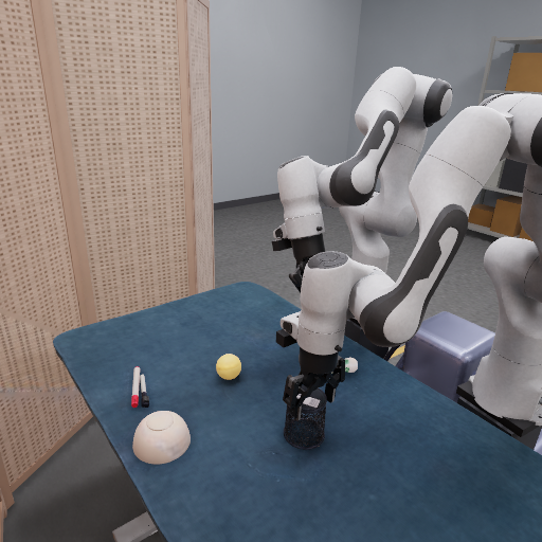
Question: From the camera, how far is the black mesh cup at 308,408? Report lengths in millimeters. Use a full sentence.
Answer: From the lens, the black mesh cup at 308,408 is about 890 millimetres away.

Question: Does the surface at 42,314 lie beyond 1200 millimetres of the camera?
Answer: Yes

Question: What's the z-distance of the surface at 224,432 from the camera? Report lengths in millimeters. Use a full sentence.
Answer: Seen from the camera, the surface at 224,432 lies at a depth of 958 millimetres.

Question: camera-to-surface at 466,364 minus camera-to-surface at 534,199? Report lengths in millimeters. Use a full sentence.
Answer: The surface at 466,364 sits deeper in the scene than the surface at 534,199, by 388 millimetres.

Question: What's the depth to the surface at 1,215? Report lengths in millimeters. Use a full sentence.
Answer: The distance from the camera to the surface at 1,215 is 1350 millimetres.

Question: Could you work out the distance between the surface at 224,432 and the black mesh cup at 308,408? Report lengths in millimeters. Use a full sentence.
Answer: From the surface at 224,432 to the black mesh cup at 308,408 it is 201 millimetres.

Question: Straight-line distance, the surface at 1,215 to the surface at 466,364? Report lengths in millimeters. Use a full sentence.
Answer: The actual distance between the surface at 1,215 and the surface at 466,364 is close to 1426 millimetres.

